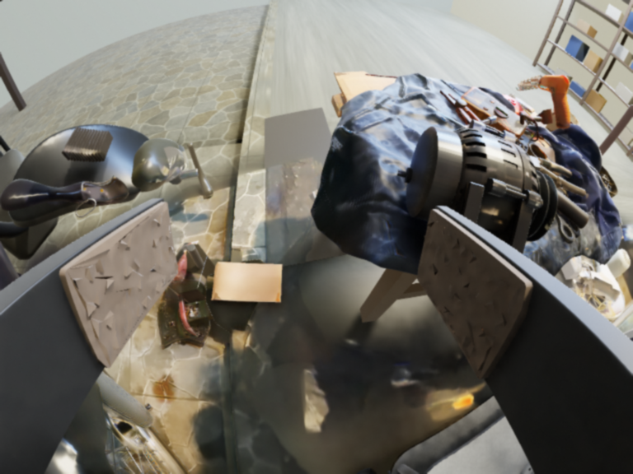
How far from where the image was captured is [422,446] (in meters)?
0.42

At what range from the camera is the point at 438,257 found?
0.07 metres

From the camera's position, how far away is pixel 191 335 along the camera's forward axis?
710 mm

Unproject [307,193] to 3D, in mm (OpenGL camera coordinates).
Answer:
(-32, 147, -926)

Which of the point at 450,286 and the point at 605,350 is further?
the point at 450,286

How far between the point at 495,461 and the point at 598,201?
0.54 metres

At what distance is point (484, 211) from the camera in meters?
0.23

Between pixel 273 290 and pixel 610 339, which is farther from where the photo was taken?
pixel 273 290

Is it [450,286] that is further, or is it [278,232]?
[278,232]

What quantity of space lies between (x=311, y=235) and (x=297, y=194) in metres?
0.17

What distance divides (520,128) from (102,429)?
0.90 metres

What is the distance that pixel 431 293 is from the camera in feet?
0.25

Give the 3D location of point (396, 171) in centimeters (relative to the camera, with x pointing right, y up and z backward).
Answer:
(10.7, 8.8, -35.2)

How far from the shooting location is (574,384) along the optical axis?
2.3cm

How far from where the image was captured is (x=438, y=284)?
2.79 inches

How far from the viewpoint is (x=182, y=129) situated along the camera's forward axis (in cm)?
126.5

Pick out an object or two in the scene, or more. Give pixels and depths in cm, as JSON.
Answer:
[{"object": "grey motorcycle", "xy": [64, 174], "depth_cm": 43.1}, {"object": "dark angular machine", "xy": [194, 281], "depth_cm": 71.8}, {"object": "blue cloth", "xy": [579, 146], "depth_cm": 39.3}]

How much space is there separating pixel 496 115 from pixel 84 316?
2.142ft
